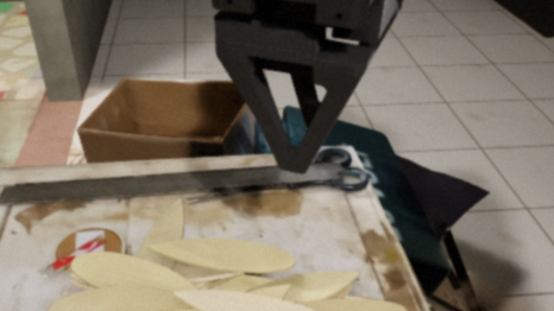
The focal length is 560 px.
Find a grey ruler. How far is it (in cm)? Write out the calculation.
Location: (14, 191)
Edge pixels: (1, 194), (345, 169)
Apparent size = sqrt((345 - 1)^2 + (194 - 169)^2) = 345 px
True size: about 32.3 cm
Distance = focal length * true size / apparent size = 560 * 32.3 / 345 = 52.4 cm
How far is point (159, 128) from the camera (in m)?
1.193
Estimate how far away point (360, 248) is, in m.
0.464
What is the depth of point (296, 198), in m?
0.515
